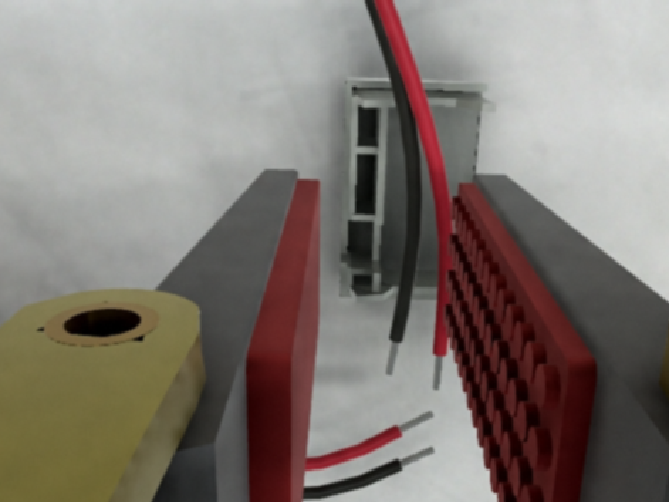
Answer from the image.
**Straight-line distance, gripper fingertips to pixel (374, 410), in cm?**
6.6 centimetres

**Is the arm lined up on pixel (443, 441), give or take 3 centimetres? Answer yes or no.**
no

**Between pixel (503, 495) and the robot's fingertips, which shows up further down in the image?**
pixel (503, 495)

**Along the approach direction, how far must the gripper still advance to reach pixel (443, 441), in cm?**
4.5 centimetres

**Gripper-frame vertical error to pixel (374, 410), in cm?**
4.8 centimetres down

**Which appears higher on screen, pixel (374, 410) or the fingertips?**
the fingertips

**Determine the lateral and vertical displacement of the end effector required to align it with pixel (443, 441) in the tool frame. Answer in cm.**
1.6 centimetres right; 5.6 centimetres down

